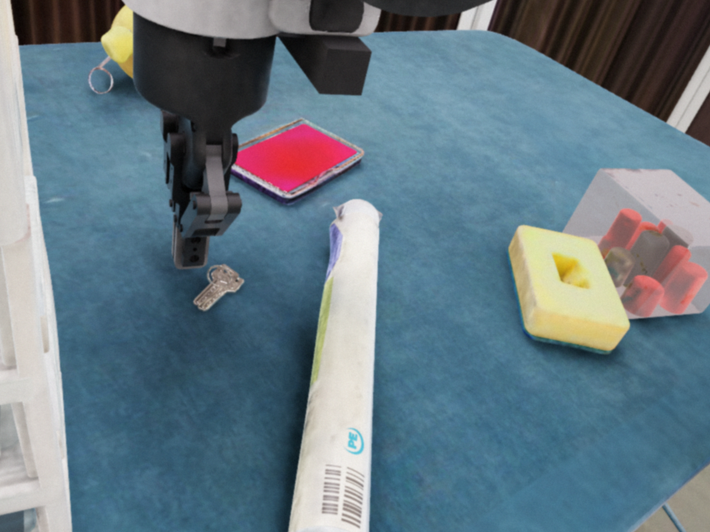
**Give an estimate of the distance between the yellow block seen at (547,284) and the yellow plush toy seen at (123,28). (in centimetres) Leave out the unit.**
43

**Is distance camera to the yellow block seen at (547,284) smaller than 30 cm?**
No

**What's the camera's distance to the flat red case seen at (322,154)? (in centimetres) Leave out the unit.**
60

**Distance, the flat red case seen at (322,154) to the point at (126,400)? (in centimetres) Leave out the unit.**
32

**is the camera less than 100 cm away from the yellow plush toy seen at (123,28)**
Yes

